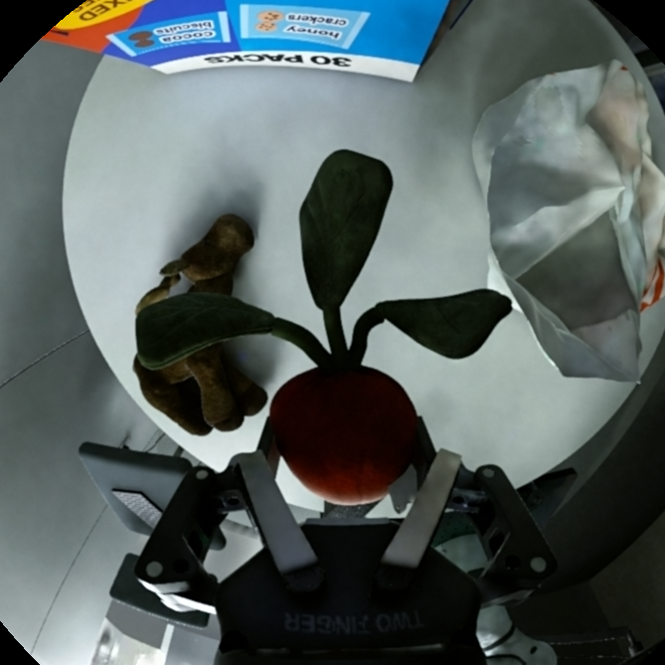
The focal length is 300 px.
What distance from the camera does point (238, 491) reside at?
0.107m

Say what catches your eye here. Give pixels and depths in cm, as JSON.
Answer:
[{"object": "white bag", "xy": [580, 140], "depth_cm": 14.9}, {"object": "red radish", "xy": [346, 426], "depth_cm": 11.8}]

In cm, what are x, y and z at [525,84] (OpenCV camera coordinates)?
(14.3, -19.3, 13.8)

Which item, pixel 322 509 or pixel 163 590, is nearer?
pixel 163 590

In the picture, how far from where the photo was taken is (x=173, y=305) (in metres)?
0.134

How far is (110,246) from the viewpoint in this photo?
0.833 ft

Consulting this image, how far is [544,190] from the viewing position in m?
0.172

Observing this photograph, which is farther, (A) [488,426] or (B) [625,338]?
(A) [488,426]

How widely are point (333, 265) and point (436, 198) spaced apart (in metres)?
0.177

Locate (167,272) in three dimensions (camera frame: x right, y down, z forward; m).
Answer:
(-0.127, -0.048, 0.204)

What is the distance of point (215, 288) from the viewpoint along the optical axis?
236mm

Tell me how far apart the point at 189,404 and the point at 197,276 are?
13.7 cm

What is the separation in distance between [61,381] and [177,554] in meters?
0.898

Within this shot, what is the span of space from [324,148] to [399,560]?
28.2 cm

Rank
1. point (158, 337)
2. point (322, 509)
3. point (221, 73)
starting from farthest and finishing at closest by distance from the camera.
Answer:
point (322, 509), point (221, 73), point (158, 337)

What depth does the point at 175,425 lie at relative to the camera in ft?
1.082

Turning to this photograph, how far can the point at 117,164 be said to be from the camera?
0.224 meters

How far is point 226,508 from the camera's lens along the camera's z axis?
10.8cm
